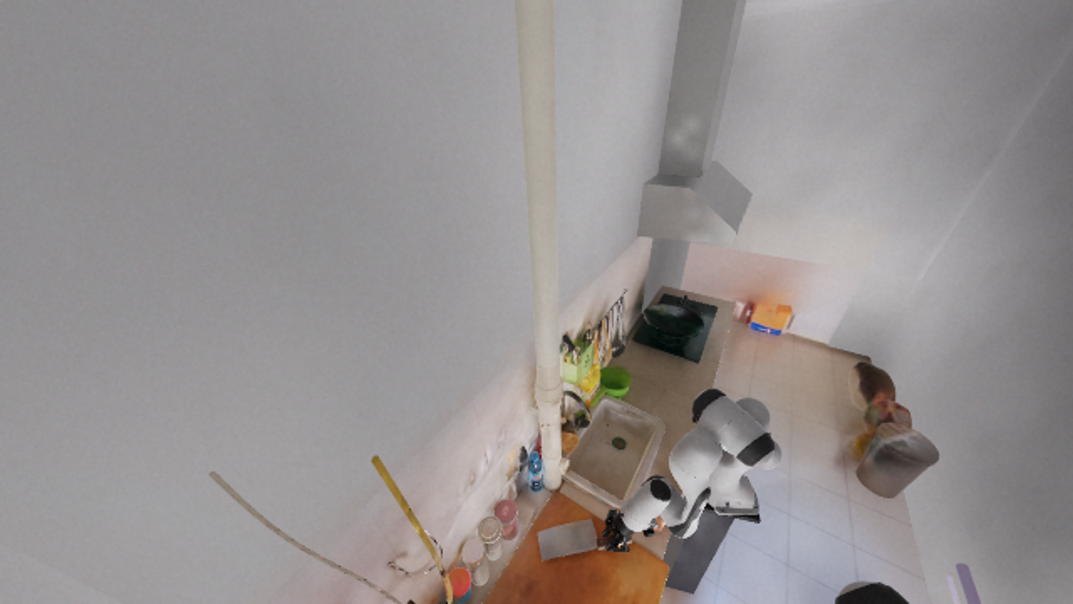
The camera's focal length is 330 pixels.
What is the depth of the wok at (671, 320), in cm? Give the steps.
Actual size ~ 31.8 cm
Opposite edges: (651, 327), (696, 313)
Size in pixels = sqrt((696 - 651)**2 + (327 - 313)**2) = 47 px
Distance = focal length * actual size / size in pixels = 330 * 31.8 / 47 = 223.3 cm
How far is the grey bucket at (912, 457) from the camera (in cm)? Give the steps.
Actual size ~ 46.1 cm
Opposite edges: (880, 496), (915, 430)
Size in pixels = sqrt((915 - 880)**2 + (496 - 430)**2) = 75 px
Distance = focal length * actual size / size in pixels = 330 * 46.1 / 75 = 202.8 cm
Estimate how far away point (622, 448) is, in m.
1.639
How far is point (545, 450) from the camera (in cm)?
124.6
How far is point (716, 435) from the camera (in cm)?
89.6
